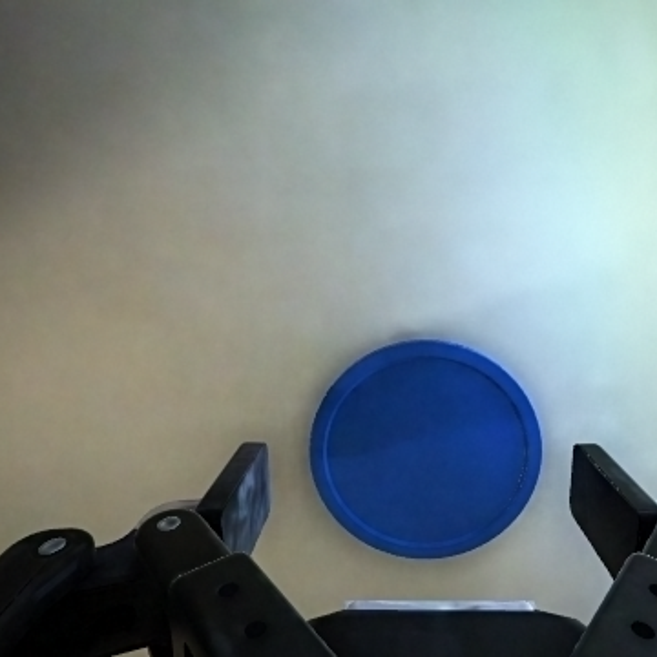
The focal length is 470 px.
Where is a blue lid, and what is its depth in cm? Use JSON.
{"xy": [462, 464], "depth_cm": 15.5}
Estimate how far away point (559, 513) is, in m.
0.161
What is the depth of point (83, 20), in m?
0.133
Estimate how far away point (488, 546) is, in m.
0.163
